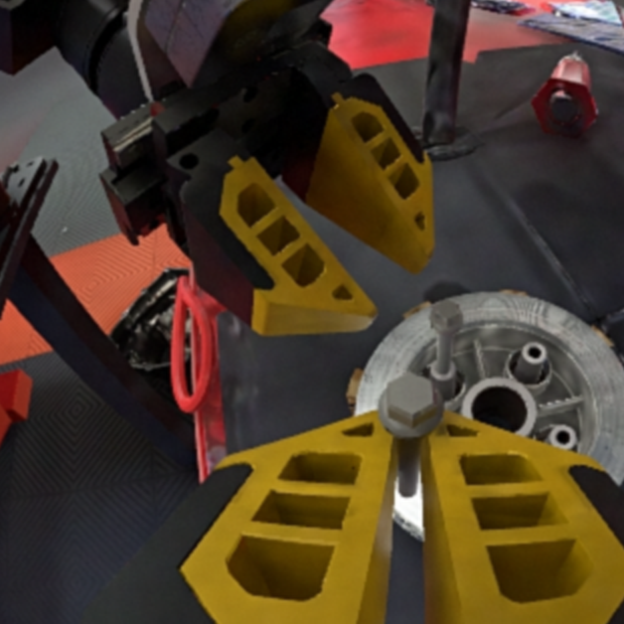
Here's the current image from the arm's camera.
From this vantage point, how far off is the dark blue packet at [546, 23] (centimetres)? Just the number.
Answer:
45.8
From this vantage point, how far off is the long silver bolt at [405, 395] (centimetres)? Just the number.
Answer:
7.3
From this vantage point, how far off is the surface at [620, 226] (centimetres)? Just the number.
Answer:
23.7
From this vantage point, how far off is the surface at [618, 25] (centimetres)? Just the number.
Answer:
43.5
